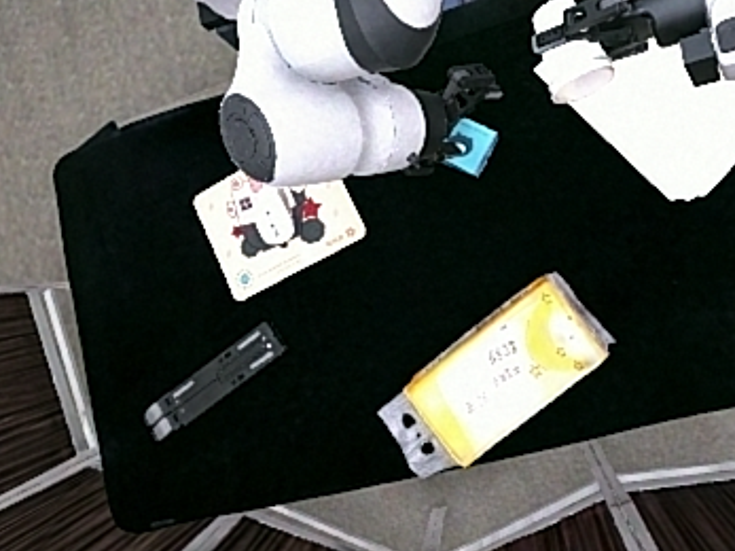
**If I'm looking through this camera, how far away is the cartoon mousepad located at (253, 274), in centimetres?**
About 85.7 cm.

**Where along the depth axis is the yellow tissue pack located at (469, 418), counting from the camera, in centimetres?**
I'd say 69.0 cm.

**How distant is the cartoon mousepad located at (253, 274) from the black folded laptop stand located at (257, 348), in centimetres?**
12.4 cm or so.

